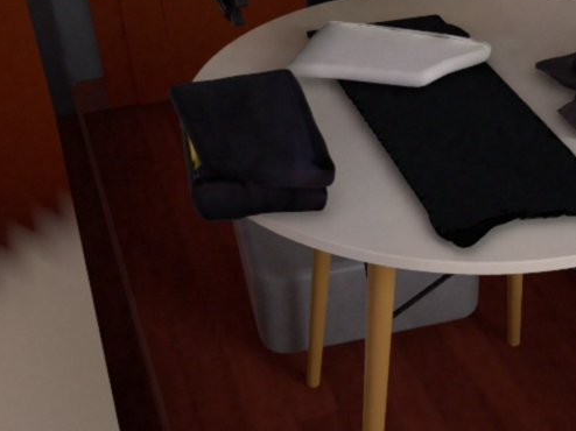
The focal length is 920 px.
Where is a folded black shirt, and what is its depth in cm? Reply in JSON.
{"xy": [229, 112], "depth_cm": 116.6}
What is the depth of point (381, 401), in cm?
135.5
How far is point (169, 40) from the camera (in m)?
2.874
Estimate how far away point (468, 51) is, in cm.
137.6
